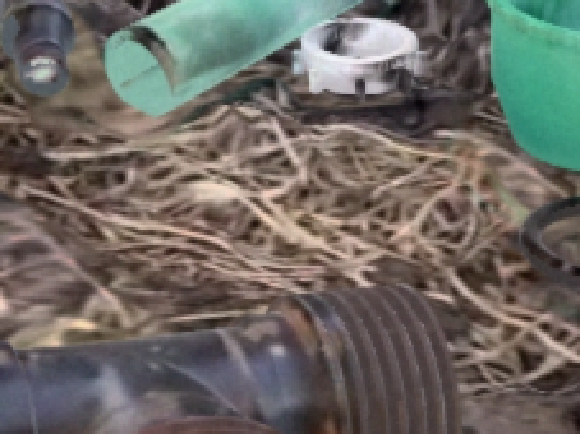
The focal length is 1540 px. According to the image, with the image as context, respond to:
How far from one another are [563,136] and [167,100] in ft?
0.366

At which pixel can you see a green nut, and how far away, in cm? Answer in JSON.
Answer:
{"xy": [578, 37], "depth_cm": 39.4}

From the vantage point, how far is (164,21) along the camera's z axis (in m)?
0.441

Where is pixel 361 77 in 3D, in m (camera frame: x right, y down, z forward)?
(0.021, -0.041, 0.452)

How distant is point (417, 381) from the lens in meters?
0.258

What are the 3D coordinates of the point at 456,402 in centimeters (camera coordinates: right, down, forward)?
(2.8, 3.1, 25.9)

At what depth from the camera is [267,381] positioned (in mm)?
255

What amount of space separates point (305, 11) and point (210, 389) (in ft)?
0.789

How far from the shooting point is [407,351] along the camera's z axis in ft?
0.851

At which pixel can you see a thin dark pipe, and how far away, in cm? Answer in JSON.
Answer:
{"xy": [47, 16], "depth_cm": 44.0}

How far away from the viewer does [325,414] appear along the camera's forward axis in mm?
254

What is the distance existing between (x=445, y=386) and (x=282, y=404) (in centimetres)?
2.9

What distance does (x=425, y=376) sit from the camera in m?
0.259

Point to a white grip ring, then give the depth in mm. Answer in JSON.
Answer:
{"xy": [323, 67], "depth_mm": 456}

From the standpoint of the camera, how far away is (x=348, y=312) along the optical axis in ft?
0.865

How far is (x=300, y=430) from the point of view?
0.828 ft
